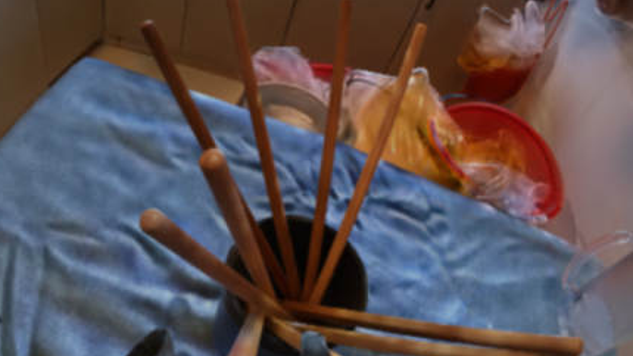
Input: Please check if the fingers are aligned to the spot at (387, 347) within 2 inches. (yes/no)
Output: no
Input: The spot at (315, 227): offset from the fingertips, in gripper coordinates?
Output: right 1.1 inches, down 1.9 inches, forward 5.1 inches
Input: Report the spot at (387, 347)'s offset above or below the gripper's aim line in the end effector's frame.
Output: down 1.9 inches
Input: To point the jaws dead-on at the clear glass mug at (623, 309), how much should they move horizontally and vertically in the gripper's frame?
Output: right 13.0 inches, down 5.9 inches
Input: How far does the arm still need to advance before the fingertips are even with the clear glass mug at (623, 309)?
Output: 5.4 inches
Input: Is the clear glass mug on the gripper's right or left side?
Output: right
